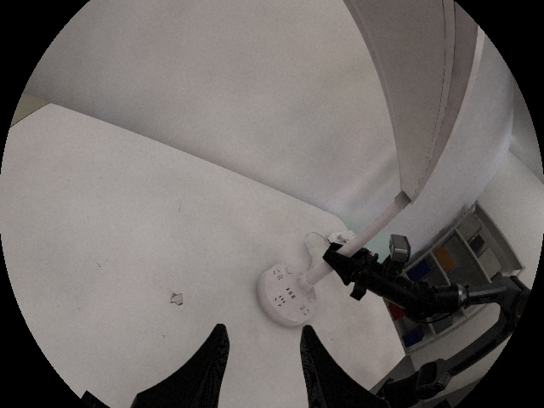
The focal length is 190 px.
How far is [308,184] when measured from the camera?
0.78 metres

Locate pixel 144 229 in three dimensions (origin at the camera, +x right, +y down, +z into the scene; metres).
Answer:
(-0.240, 0.047, 0.298)

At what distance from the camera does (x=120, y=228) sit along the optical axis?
0.860ft

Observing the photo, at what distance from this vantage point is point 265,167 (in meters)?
0.68

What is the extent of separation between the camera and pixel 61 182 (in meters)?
0.21

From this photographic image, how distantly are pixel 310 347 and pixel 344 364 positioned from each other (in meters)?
0.41

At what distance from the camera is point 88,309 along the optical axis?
14.1 cm

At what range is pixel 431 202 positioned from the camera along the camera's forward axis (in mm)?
1123

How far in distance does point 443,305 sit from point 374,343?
0.31 m

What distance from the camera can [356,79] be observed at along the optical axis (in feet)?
1.63

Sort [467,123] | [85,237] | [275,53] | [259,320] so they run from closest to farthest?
[85,237] < [259,320] < [275,53] < [467,123]

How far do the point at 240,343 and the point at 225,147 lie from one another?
557mm

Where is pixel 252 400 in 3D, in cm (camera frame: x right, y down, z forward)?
(-3.1, 30.5, 17.6)

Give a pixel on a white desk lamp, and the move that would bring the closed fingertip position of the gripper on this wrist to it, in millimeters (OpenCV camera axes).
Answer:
(437,91), offset (49, -109, -64)

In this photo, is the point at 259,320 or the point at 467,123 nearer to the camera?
the point at 259,320

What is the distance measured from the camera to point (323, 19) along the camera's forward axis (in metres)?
0.35

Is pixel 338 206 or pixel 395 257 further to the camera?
pixel 338 206

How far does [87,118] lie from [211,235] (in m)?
0.57
